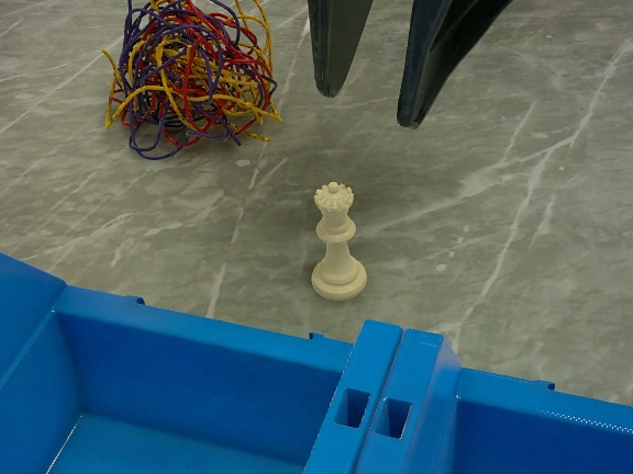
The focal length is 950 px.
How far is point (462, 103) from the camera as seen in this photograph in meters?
0.53

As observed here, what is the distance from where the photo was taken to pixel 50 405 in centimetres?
36.5

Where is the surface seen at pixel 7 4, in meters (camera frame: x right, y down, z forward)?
(-0.209, -0.157, 0.646)

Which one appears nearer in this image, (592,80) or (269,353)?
(269,353)

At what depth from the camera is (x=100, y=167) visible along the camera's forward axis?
51.0 cm

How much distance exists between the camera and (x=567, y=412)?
1.010 feet

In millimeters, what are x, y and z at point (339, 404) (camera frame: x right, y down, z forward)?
(6, 44, 248)

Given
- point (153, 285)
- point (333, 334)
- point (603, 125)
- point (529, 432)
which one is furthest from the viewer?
point (603, 125)

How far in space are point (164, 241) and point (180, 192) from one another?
0.04 m

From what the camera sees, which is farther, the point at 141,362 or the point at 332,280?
the point at 332,280

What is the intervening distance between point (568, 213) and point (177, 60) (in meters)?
0.21

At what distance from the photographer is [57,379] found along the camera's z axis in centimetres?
36.7

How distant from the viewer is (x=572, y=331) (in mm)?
407

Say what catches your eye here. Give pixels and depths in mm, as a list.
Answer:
- yellow cable [254, 18]: 509 mm
- red cable [187, 82]: 488 mm
- purple cable [155, 144]: 506 mm

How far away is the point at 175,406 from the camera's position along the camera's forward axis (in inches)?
14.59

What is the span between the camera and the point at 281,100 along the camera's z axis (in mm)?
545

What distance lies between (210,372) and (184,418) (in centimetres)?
3.2

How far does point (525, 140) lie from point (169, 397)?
0.798 feet
